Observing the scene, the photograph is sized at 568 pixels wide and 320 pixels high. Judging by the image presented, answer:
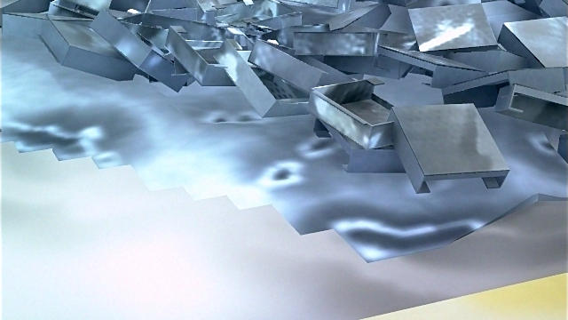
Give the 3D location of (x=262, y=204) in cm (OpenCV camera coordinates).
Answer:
(-0.9, 1.9, 46.2)

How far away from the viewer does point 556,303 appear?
1.294 feet

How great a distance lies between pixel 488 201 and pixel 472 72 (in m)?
0.097

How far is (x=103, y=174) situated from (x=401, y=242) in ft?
0.468

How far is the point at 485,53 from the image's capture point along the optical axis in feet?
1.797

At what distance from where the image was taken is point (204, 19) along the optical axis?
686mm

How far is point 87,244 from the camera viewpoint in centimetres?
42.4

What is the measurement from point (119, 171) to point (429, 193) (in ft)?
0.465

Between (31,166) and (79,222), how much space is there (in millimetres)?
62

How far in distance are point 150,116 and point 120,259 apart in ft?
0.436

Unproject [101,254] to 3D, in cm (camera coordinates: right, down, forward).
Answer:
(-7.2, 3.7, 41.7)

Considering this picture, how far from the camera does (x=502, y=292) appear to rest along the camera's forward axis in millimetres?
401

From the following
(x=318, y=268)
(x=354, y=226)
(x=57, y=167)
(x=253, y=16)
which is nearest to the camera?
(x=318, y=268)

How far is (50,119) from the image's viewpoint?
20.97 inches

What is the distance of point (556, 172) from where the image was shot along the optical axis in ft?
1.635

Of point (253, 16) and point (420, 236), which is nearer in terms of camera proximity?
point (420, 236)

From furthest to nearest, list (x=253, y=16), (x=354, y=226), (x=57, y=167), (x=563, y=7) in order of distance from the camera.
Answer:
(x=253, y=16), (x=563, y=7), (x=57, y=167), (x=354, y=226)

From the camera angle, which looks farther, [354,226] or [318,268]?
[354,226]

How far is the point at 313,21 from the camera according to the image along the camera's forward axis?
70.5cm

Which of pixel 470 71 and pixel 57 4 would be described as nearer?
pixel 470 71

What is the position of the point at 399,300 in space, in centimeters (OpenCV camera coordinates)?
(4.3, 5.2, 39.4)

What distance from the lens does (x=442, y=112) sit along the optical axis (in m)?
0.481

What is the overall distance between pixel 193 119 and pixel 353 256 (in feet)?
0.501
